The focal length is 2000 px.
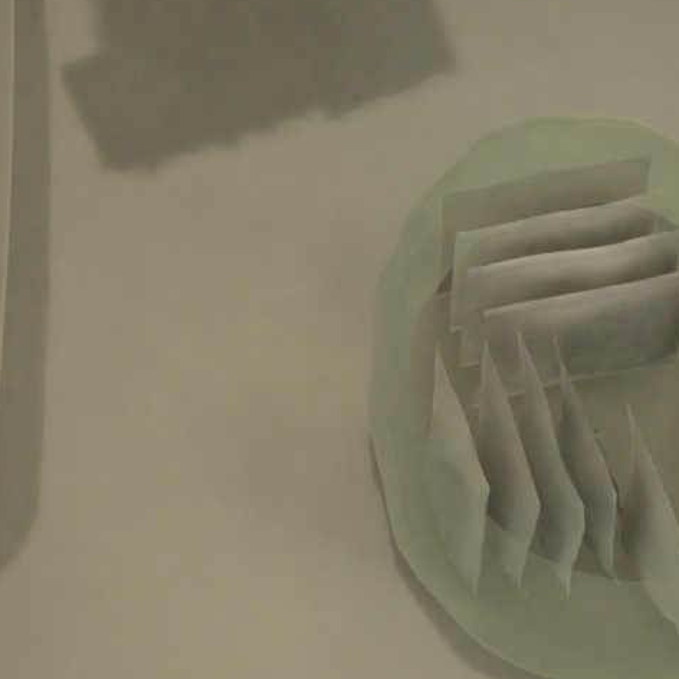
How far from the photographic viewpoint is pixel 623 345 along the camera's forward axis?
1.778 feet

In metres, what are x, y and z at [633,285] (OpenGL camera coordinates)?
(0.078, 0.014, -0.529)

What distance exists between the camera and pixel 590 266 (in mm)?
537

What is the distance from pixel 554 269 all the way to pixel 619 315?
0.070 feet

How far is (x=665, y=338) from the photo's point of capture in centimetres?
54.3

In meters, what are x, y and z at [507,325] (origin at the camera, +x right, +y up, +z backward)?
(0.044, 0.004, -0.529)

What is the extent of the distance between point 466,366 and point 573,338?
0.043 meters

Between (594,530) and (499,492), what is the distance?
0.087 feet

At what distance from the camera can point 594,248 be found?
534mm

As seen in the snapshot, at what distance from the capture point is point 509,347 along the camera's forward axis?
538 millimetres

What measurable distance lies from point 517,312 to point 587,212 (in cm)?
3.8

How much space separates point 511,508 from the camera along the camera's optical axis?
0.503 m

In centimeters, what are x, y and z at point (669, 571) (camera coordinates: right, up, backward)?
(8.2, -5.7, -49.1)

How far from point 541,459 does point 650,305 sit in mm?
59

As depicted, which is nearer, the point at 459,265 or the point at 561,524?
the point at 561,524

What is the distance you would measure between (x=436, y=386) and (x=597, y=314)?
49mm

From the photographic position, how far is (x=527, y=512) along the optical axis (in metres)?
0.492

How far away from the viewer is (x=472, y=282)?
0.534m

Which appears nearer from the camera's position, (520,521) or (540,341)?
(520,521)

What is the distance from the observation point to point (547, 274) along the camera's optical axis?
0.537 meters
